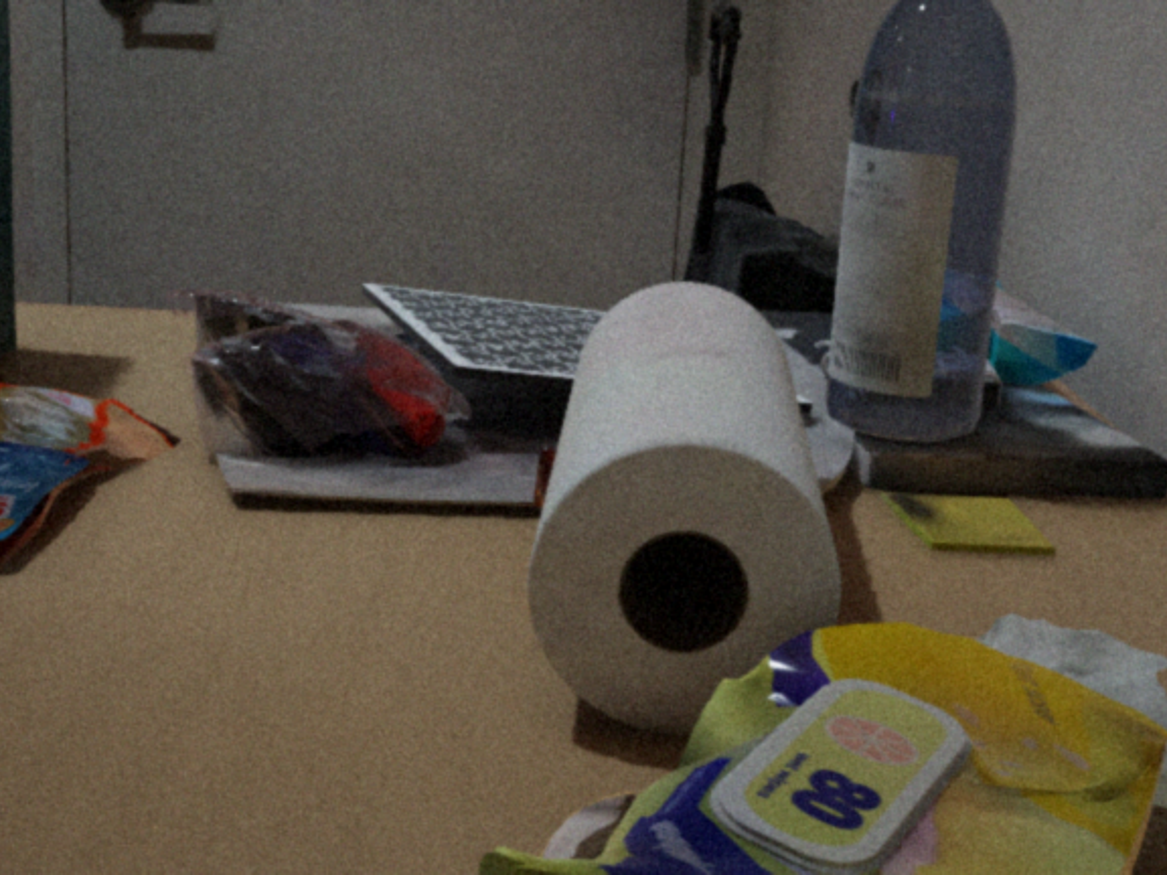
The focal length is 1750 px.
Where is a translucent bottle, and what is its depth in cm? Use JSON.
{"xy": [930, 152], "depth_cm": 86.2}
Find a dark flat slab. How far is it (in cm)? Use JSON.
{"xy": [1001, 460], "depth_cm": 89.1}
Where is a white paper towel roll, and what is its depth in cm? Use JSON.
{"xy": [706, 470], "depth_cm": 57.2}
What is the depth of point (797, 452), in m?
0.626
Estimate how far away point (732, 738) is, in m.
0.513
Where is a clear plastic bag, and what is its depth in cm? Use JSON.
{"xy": [325, 367], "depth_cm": 86.5}
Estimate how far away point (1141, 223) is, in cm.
104.2
